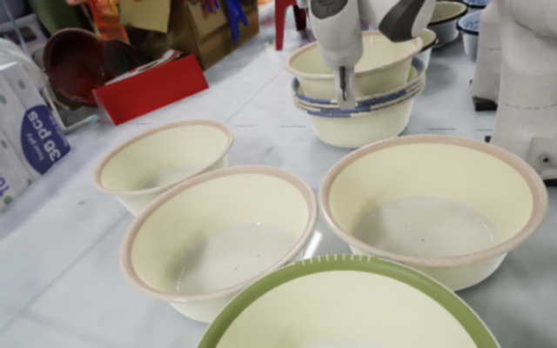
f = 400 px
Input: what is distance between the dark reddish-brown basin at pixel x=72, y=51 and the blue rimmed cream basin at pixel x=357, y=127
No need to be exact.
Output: 151 cm
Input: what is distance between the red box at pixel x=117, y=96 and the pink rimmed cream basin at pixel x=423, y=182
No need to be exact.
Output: 126 cm
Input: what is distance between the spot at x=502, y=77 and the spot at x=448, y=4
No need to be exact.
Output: 111 cm
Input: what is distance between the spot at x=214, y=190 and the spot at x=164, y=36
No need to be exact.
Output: 138 cm
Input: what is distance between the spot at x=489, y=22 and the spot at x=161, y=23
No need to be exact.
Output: 135 cm
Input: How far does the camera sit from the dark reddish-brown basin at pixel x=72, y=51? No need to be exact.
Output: It's roughly 186 cm from the lens.
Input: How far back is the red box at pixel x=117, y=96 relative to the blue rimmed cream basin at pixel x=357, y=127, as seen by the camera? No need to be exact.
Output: It's 58 cm deeper.
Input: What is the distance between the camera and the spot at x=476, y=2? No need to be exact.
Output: Maybe 177 cm.
